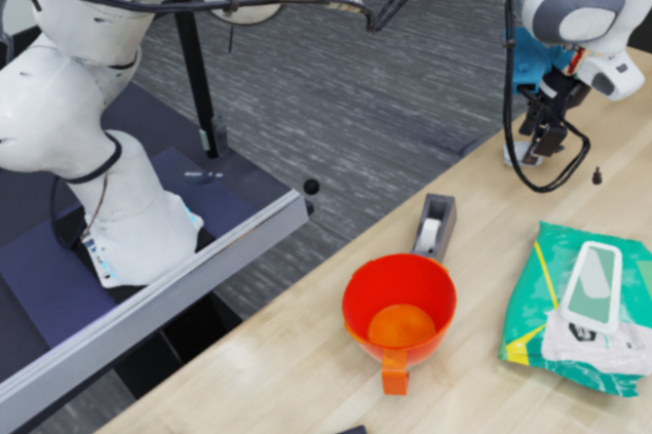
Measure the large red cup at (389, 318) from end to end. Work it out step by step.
True size: about 14.1 cm
Edges: (367, 352), (430, 258)
Size in pixels = sqrt((430 - 367)^2 + (352 - 258)^2) = 113 px
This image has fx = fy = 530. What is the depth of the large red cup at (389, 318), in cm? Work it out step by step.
Depth = focal length * true size / size in pixels = 530 * 14.1 / 113 = 66.1 cm
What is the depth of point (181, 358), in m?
1.104
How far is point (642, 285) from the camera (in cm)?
66.7
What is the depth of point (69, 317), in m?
0.818
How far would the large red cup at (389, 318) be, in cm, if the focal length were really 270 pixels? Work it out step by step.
Depth = focal length * true size / size in pixels = 270 * 14.1 / 113 = 33.7 cm
